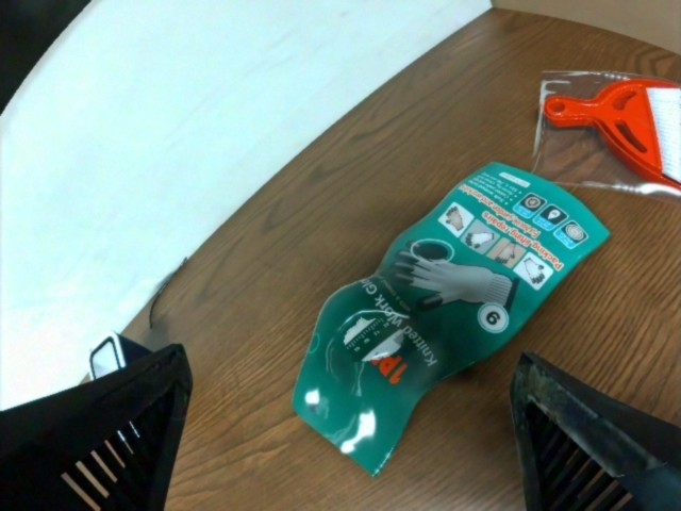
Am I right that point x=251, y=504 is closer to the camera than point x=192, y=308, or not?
Yes
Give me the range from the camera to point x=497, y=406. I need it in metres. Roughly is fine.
0.21 metres
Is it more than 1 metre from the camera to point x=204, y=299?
No
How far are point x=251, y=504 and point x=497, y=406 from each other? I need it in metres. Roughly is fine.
0.23 metres
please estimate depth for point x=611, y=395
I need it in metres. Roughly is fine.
0.17 metres
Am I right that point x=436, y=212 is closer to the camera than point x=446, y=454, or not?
No
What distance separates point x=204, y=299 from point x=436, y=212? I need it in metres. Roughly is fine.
0.32 metres
